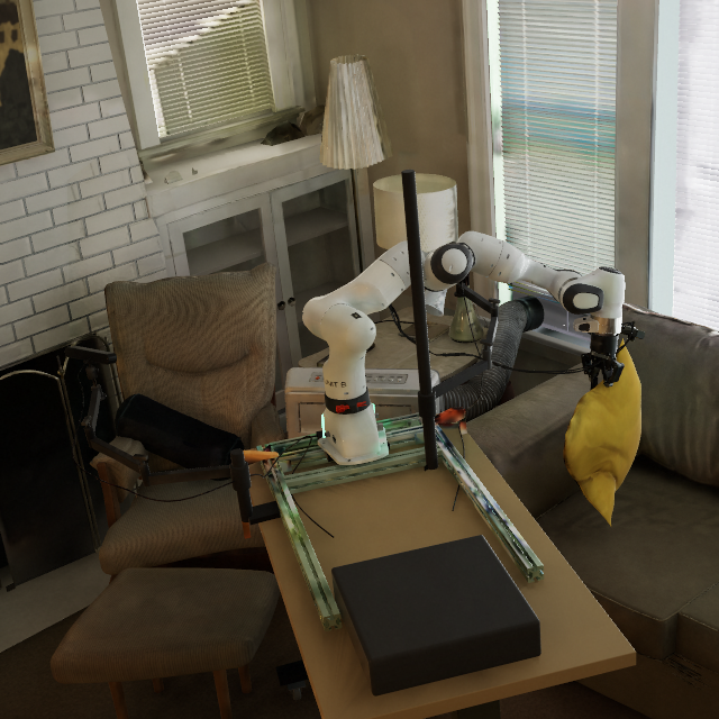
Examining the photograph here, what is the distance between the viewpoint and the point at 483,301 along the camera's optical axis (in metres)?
3.370

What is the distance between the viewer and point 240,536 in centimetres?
357.9

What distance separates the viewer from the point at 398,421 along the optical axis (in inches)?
126.20

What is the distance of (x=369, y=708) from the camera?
2.201 metres

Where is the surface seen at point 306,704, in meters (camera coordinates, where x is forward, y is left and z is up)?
(3.483, 0.162, -1.046)

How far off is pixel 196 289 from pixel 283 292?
0.898 metres

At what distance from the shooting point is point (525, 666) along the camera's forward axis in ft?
7.440

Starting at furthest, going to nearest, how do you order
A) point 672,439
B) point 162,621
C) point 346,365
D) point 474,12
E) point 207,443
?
point 474,12 → point 207,443 → point 672,439 → point 162,621 → point 346,365

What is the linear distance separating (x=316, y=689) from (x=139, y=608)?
119.9cm

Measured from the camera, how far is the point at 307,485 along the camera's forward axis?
9.755ft

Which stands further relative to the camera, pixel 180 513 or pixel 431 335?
pixel 431 335

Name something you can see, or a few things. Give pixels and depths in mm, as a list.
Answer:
- yellow pillow (603, 445): 3213 mm
- ottoman (224, 613): 3278 mm
- black cushion (136, 417): 3853 mm
- floor lamp (352, 96): 4378 mm

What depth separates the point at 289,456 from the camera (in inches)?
121.25

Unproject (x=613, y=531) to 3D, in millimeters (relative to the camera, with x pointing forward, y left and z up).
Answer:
(3364, -744, -505)

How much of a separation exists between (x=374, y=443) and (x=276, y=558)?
458 mm

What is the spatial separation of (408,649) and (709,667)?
1.186 metres

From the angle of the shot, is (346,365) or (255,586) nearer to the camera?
(346,365)

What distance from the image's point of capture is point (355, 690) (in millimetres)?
2252
